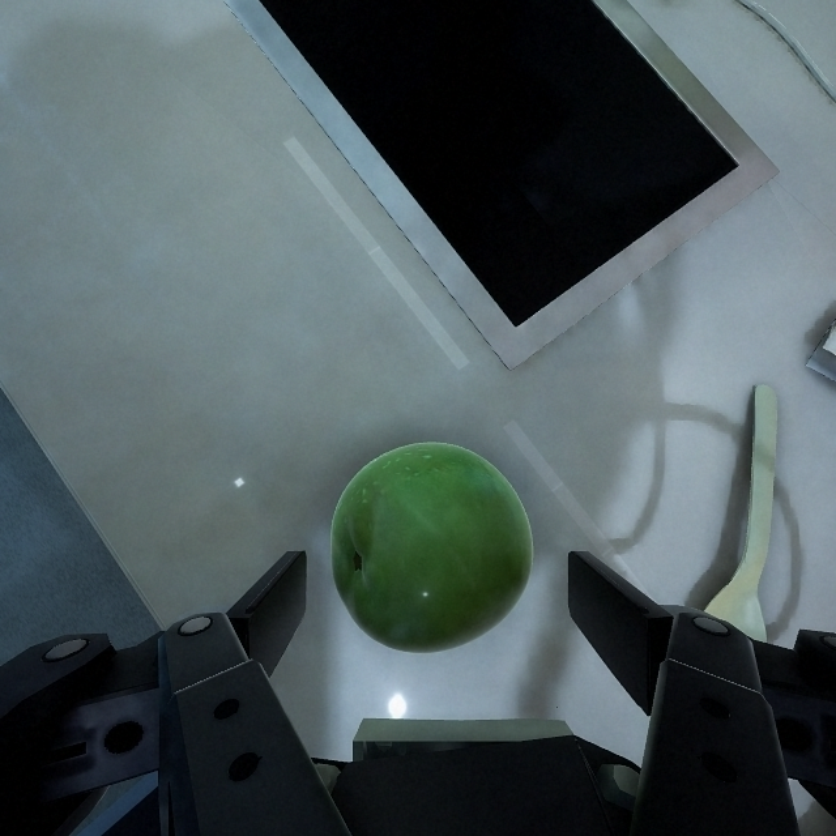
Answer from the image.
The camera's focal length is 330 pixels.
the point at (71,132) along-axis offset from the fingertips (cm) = 5.1
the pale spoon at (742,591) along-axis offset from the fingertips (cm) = 3.0
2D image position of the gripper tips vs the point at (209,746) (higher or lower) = higher
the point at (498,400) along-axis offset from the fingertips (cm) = 4.4
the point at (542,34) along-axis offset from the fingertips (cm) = 9.8
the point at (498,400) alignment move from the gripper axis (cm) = right: 3.4 / up: 6.2
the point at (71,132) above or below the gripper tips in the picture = above
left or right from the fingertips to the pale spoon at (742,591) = right
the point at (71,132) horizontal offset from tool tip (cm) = left: 18.6
